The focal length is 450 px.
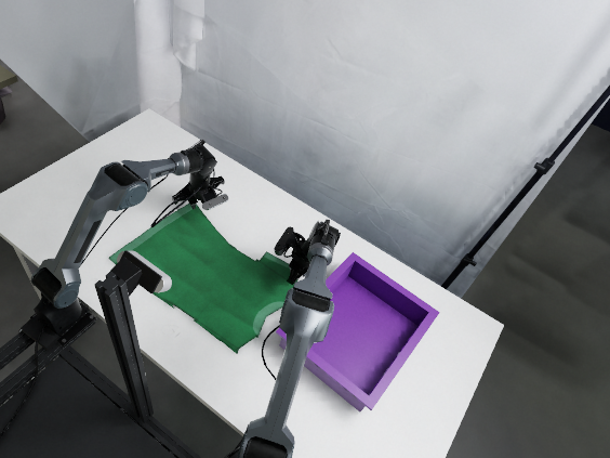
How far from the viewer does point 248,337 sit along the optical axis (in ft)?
3.74

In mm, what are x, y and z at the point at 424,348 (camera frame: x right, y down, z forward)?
(318, 321, 1235)

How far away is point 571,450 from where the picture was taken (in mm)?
1929

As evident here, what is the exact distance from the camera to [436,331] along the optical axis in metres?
1.28

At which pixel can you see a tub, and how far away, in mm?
[387,336], 1231 mm

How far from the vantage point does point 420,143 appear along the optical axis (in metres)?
1.44

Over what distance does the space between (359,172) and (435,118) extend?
33.4cm

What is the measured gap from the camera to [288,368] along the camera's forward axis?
0.82 m

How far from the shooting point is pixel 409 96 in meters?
1.37

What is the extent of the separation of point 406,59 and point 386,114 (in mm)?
177

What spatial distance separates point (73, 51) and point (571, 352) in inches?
97.09

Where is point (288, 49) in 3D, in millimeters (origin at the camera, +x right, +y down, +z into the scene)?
(-57, -566, 1469)

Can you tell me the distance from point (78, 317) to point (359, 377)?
0.72 m

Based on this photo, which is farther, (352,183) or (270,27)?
(352,183)

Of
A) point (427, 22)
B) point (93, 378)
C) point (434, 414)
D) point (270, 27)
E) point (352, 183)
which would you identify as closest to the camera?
point (93, 378)

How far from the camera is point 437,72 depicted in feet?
4.22

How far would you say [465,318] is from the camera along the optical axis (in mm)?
1325

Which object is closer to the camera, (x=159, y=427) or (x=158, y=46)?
(x=159, y=427)
